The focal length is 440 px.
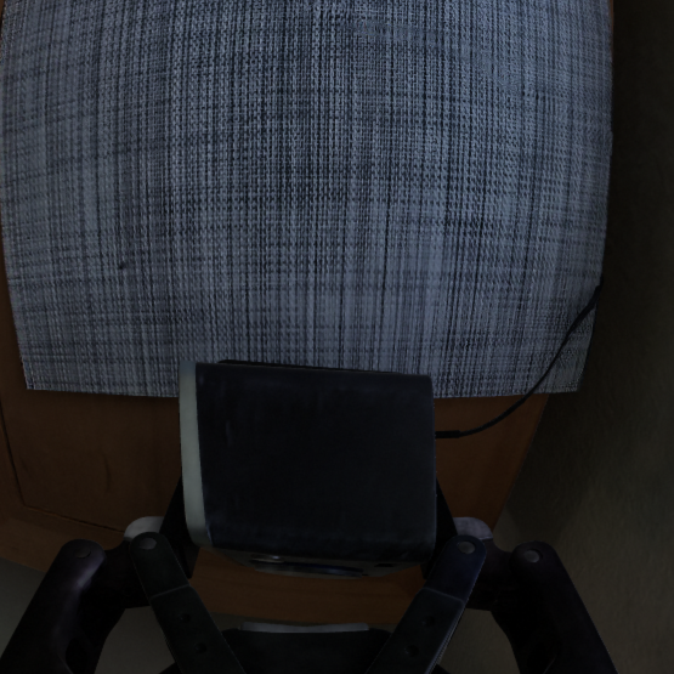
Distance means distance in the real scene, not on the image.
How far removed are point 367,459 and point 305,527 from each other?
0.026 metres

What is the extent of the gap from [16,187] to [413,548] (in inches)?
9.57

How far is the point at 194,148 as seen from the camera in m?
0.185

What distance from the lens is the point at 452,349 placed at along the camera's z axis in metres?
0.225

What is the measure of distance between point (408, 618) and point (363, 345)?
0.490ft

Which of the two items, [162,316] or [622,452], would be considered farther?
[622,452]

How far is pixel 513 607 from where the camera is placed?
0.345 feet

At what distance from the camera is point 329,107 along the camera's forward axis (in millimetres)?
183

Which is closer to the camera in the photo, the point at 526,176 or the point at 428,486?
the point at 428,486

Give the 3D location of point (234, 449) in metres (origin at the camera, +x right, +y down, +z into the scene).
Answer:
(-0.029, 0.033, 0.122)

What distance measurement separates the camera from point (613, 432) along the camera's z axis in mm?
270

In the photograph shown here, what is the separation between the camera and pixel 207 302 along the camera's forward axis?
21.0 cm

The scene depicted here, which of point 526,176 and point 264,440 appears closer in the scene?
point 264,440

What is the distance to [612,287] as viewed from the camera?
290 millimetres

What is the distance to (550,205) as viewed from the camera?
0.662 feet

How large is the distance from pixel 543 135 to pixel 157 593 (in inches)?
9.49

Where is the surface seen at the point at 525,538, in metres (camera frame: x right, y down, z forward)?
(0.174, 0.183, 0.352)
